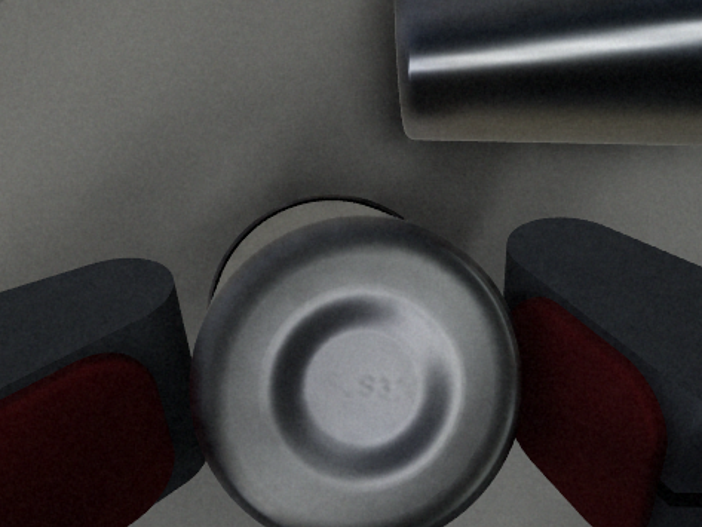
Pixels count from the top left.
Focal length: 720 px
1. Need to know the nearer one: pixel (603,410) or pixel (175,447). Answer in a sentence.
Between pixel (603,410) and pixel (175,447), the one closer to the camera is pixel (603,410).
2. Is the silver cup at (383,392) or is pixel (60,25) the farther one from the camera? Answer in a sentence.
Between pixel (60,25) and the silver cup at (383,392), the one that lies farther from the camera is pixel (60,25).
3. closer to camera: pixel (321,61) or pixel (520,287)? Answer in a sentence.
In this photo, of pixel (321,61) and pixel (520,287), the one closer to the camera is pixel (520,287).
